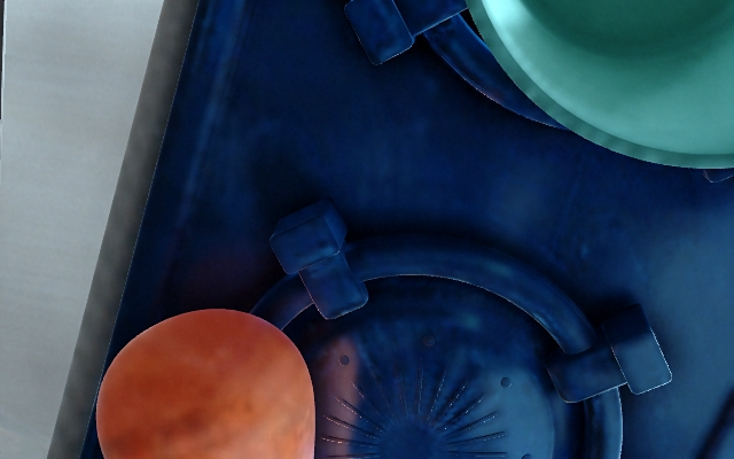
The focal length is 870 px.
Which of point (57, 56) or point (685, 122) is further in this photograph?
point (57, 56)

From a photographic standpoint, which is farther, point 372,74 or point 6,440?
point 6,440

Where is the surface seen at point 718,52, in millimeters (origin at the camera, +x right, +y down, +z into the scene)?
(47, -24, 117)

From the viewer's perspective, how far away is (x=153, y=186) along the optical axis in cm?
14.9

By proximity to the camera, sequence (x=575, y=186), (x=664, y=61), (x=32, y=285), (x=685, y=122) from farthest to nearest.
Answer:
(x=32, y=285)
(x=575, y=186)
(x=664, y=61)
(x=685, y=122)

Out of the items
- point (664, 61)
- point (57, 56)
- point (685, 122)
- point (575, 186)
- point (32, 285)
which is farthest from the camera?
point (32, 285)

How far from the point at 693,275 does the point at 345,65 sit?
0.068 m

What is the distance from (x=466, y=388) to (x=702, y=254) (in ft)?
0.149

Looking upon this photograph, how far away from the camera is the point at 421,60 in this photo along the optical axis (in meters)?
0.140

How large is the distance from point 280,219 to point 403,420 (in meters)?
0.040

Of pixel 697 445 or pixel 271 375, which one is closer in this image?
pixel 271 375

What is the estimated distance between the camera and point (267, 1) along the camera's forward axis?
0.457ft

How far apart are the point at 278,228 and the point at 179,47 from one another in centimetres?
3.6

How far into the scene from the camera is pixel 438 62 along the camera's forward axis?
14.0 cm

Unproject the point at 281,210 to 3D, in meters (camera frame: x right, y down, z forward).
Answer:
(-0.015, -0.003, 0.150)

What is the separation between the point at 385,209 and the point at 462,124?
1.9 cm

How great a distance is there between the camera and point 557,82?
0.100m

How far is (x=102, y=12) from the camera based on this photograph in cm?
25.1

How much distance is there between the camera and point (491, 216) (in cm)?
14.7

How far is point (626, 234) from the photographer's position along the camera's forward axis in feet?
0.478

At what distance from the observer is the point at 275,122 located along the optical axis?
5.71 inches

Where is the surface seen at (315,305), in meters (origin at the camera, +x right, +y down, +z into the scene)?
(-0.009, 0.013, 0.146)
